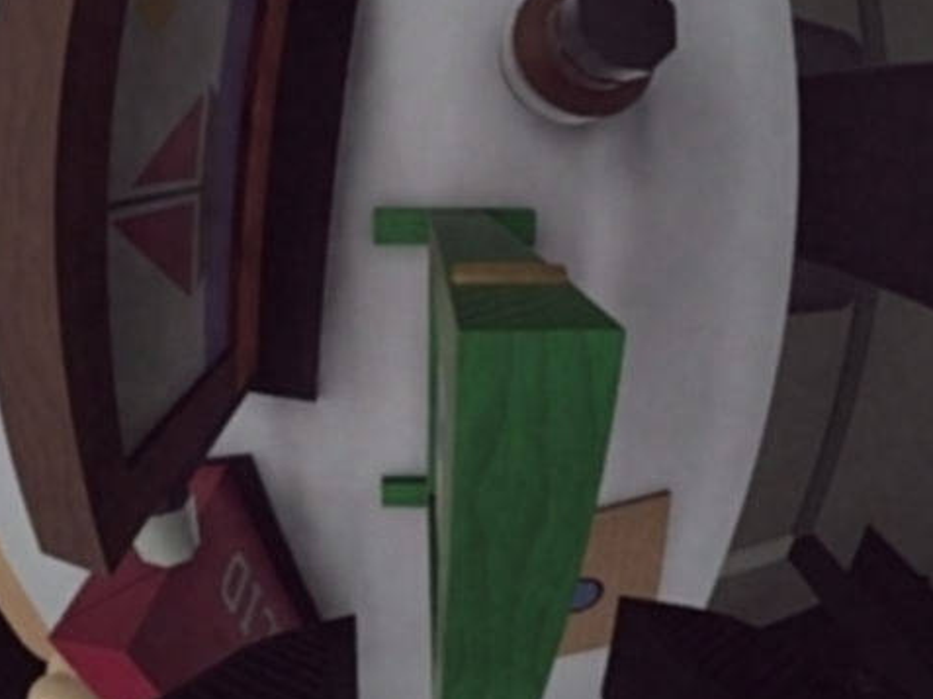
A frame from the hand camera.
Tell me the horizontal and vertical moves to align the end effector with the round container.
right: 2.8 cm / up: 14.6 cm

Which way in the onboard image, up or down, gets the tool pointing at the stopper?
up

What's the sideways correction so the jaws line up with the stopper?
right: 3.6 cm

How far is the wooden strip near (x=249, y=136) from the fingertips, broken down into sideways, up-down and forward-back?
left: 6.6 cm / up: 12.4 cm / forward: 6.9 cm

